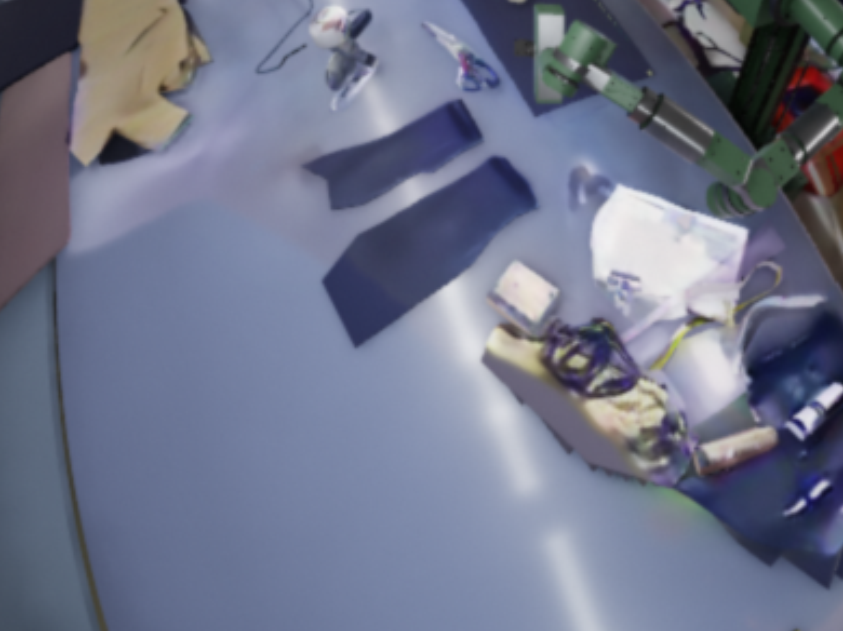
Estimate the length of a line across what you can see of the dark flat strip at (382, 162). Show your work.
Physical size ≈ 35.4 cm
Opposite edges: (328, 186), (475, 123)
Size in the image = √((475 - 328)² + (186 - 123)²) = 160 px
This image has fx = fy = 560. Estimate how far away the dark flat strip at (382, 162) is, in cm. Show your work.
Depth = focal length × physical size / size in the image = 560 × 35.4 / 160 = 123.9 cm
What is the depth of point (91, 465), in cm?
112.1
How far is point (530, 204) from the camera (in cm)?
109.6
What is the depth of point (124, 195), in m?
1.385
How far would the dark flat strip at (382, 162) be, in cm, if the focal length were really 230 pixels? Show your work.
Depth = focal length × physical size / size in the image = 230 × 35.4 / 160 = 50.9 cm
